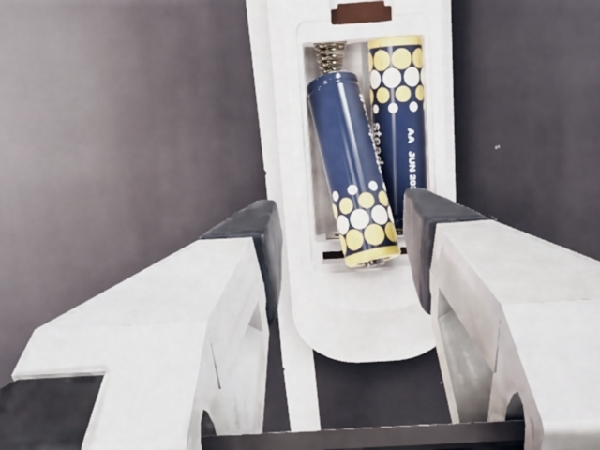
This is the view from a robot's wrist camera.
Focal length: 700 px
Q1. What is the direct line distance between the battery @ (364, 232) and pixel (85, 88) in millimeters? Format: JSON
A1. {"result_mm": 91}

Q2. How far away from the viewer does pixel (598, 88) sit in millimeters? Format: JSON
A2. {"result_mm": 194}

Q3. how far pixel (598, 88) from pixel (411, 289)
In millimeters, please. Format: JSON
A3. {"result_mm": 78}

